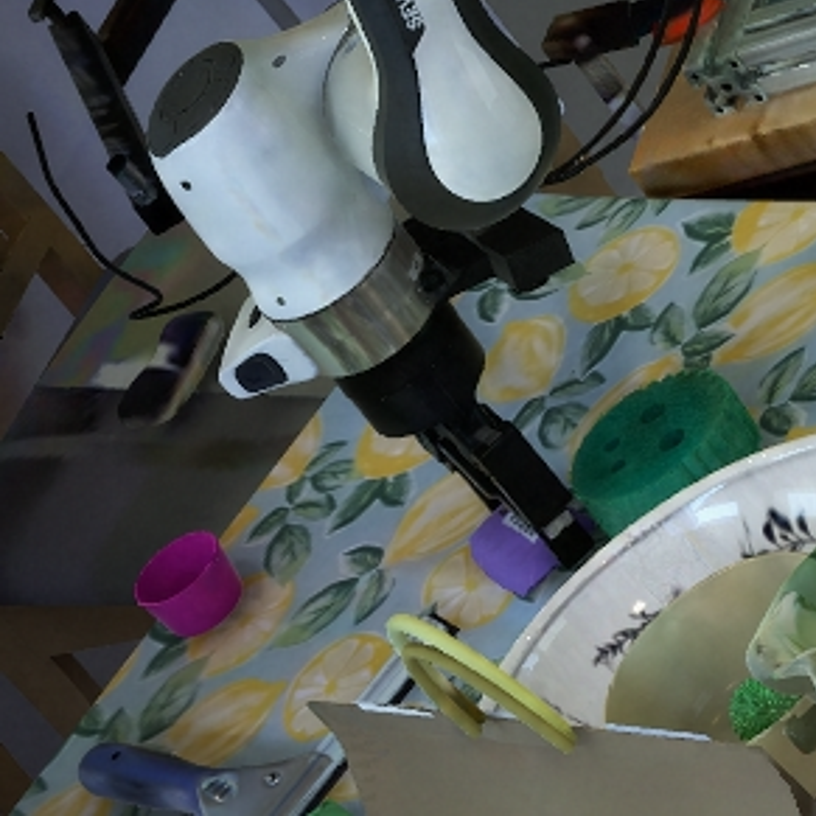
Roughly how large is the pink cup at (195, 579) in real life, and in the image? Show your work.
Physical size ≈ 5.4 cm
Endpoints: (157, 619), (223, 552)
Size in pixels = √((223 - 157)² + (619 - 552)²) = 94 px
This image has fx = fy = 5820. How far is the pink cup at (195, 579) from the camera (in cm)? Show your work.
Depth = focal length · physical size / size in pixels = 5820 · 5.4 / 94 = 334.3 cm
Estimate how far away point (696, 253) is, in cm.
335.0
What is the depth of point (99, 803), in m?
3.264
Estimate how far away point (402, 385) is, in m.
3.114
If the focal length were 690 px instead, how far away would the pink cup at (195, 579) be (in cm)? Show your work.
Depth = focal length · physical size / size in pixels = 690 · 5.4 / 94 = 39.6 cm
